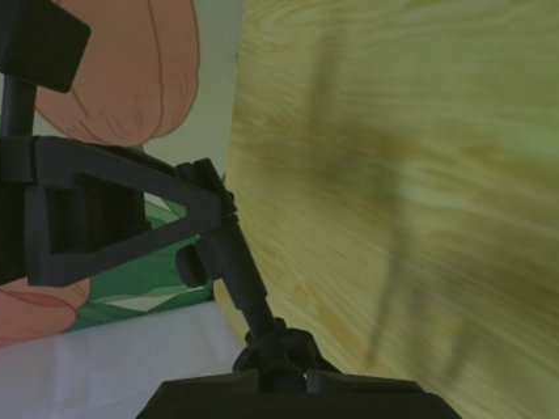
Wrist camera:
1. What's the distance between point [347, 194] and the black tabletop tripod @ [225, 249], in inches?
about 7.4 inches
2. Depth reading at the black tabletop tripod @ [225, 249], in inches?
about 6.0 inches
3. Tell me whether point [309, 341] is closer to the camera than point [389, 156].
yes
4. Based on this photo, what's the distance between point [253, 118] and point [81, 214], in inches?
about 14.3 inches
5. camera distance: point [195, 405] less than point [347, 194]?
yes
